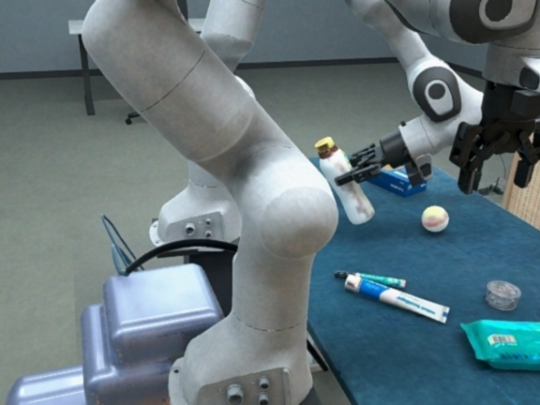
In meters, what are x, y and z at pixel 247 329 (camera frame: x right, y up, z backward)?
(-0.032, -0.177, -0.733)

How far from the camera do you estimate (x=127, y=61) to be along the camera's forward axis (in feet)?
1.75

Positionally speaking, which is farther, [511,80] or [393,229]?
[393,229]

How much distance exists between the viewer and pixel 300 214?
0.57 meters

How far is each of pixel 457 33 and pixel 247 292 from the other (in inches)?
16.35

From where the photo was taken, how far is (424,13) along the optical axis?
26.48 inches

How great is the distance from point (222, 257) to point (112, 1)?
77.6 centimetres

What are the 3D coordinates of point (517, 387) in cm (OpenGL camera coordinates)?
(39.2, -29.3, -84.9)

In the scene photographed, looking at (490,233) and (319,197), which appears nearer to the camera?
(319,197)

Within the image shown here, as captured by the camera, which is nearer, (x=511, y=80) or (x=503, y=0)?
(x=503, y=0)

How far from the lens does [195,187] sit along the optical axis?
117.3cm

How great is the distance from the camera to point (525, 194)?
2288 mm

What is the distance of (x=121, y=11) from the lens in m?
0.52

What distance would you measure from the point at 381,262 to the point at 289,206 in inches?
25.95

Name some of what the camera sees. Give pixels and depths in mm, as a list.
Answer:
- teal tissue pack (520, 350): 873 mm
- white ball (432, 216): 1286 mm
- white bottle (333, 167): 1174 mm

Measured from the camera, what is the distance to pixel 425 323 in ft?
3.24

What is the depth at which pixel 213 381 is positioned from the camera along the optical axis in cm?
73.7

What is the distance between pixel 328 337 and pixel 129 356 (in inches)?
13.71
